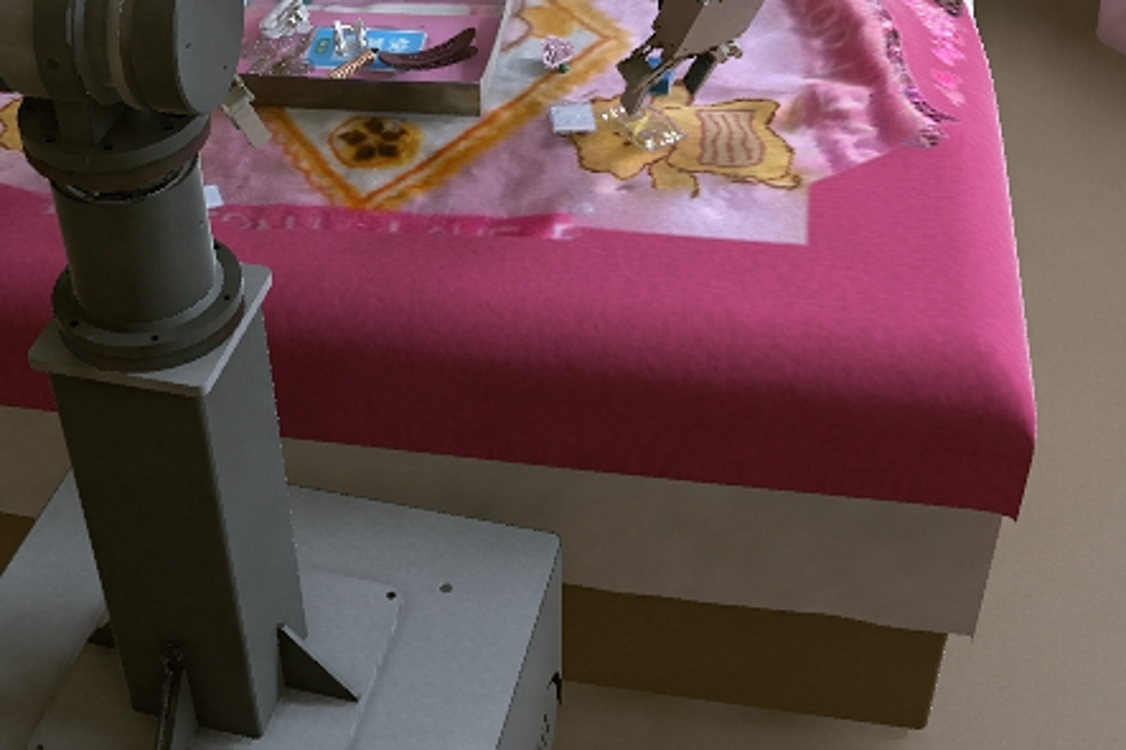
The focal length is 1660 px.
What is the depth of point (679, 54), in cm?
151.9
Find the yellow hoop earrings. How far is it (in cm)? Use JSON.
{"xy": [651, 123], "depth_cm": 166.6}
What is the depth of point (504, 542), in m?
1.532
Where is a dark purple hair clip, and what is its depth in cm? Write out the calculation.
Location: (405, 62)
Endpoints: (387, 66), (469, 44)
Size in the image = √((469 − 387)² + (66 − 44)²) = 85 px
True size ≈ 9.3 cm
Depth = focal length × true size / size in the image = 1660 × 9.3 / 85 = 181.6 cm
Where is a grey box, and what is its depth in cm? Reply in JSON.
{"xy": [341, 95], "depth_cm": 173.4}
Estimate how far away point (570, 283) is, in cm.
149.4
